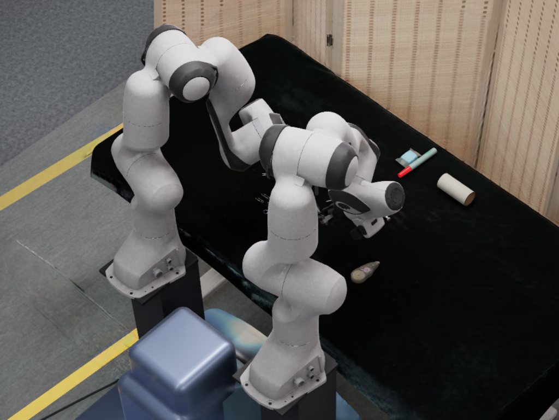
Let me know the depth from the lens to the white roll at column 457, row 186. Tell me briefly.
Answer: Roughly 11.4 feet.
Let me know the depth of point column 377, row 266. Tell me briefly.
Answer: Roughly 11.0 feet.
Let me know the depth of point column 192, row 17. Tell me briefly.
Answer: Roughly 14.3 feet.
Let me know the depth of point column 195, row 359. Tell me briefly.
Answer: Roughly 10.4 feet.
